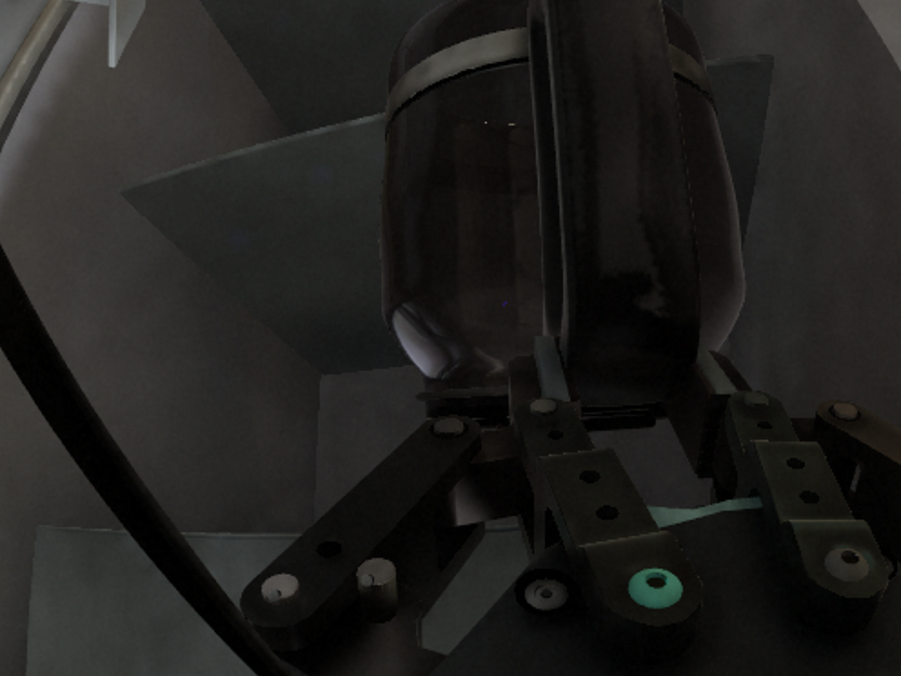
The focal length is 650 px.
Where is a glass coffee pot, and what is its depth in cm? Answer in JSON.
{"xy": [593, 88], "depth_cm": 14.0}
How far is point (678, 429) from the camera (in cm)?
15.3
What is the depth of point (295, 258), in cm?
45.5
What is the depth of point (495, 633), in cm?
7.5
